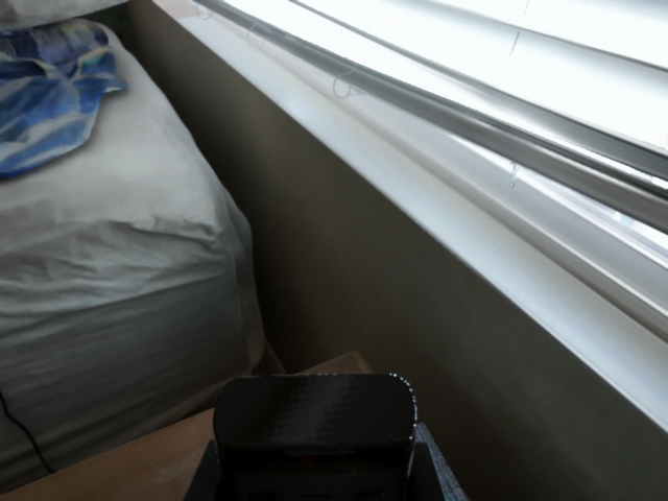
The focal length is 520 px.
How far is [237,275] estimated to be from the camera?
75.4 cm

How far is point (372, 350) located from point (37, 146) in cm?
60.7

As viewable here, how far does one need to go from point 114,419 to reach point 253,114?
0.522 metres

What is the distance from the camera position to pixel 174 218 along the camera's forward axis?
696 mm

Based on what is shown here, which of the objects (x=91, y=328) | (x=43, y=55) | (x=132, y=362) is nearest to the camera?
(x=91, y=328)

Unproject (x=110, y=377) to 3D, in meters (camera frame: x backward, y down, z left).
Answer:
(-0.691, 0.169, 0.298)

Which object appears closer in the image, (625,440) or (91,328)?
(625,440)

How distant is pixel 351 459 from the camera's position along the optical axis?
0.406ft

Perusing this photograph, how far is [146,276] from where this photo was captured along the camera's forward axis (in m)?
0.642

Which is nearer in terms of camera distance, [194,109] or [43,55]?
[43,55]

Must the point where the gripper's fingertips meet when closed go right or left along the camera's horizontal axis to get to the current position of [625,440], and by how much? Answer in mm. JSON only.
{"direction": "right", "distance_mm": 202}

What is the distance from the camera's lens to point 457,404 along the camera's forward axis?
21.31 inches

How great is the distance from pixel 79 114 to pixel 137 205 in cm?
31.6

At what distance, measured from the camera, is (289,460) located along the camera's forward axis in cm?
12.4

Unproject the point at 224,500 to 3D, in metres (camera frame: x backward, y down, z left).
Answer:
(-0.137, 0.066, 0.029)

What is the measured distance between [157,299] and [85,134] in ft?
1.248

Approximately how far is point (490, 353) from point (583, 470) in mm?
114

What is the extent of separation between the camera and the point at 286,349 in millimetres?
1142

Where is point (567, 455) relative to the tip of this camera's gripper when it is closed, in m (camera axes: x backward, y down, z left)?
(-0.255, 0.097, -0.189)

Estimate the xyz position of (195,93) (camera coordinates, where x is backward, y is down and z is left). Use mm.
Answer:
(-1229, -372, 327)

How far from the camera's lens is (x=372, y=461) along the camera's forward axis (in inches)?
4.89

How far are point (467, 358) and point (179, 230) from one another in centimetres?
39.5

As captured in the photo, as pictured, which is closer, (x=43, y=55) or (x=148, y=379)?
(x=148, y=379)

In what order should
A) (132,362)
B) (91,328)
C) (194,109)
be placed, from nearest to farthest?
1. (91,328)
2. (132,362)
3. (194,109)

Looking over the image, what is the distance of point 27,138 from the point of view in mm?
833

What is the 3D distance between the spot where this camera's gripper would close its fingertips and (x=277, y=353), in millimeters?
1105

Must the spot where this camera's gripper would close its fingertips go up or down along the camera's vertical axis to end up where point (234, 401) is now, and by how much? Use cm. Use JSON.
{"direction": "up", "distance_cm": 2.6}
